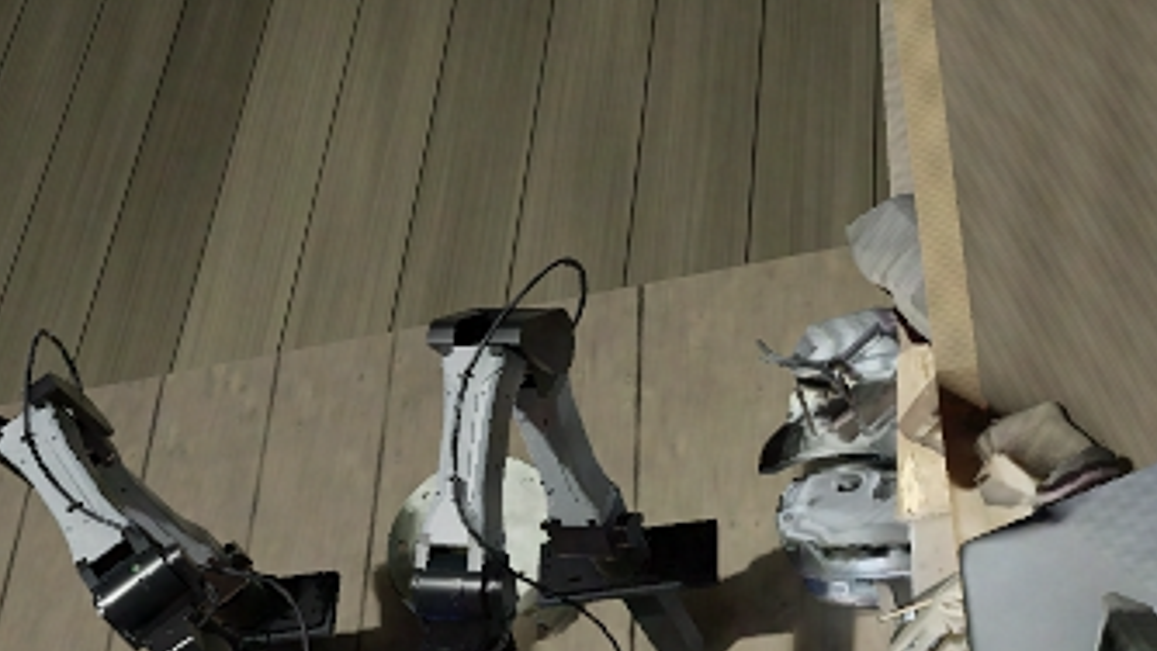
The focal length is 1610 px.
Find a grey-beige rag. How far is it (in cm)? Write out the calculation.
Pixel: (1054, 438)
Edge pixels: (980, 496), (1069, 412)
Apparent span = √((1069 - 980)² + (496 - 412)²) = 122 px
Real span ≈ 10.5 cm
Depth = focal length · real span / apparent span = 1610 · 10.5 / 122 = 138.6 cm
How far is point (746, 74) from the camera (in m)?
2.520
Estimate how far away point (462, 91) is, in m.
2.668
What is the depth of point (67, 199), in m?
2.790
